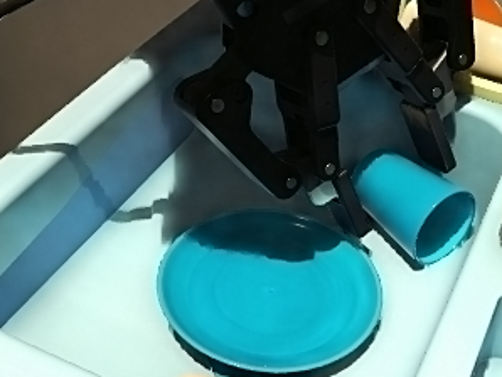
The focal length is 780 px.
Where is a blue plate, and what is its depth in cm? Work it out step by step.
Location: (327, 290)
Opposite edges: (157, 291), (382, 291)
Size in pixels = 382 − 157 = 225 px
Physical size ≈ 9.9 cm
Depth = focal length × physical size ÷ size in pixels = 780 × 9.9 ÷ 225 = 34.3 cm
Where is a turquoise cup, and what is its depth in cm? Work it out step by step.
Location: (413, 201)
Opposite edges: (392, 237), (427, 170)
Size in pixels = √((427 − 392)² + (237 − 170)²) = 76 px
Physical size ≈ 3.6 cm
Depth = focal length × physical size ÷ size in pixels = 780 × 3.6 ÷ 76 = 36.9 cm
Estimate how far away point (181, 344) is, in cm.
32.8
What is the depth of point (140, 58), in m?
0.377
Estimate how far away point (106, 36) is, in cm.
124.9
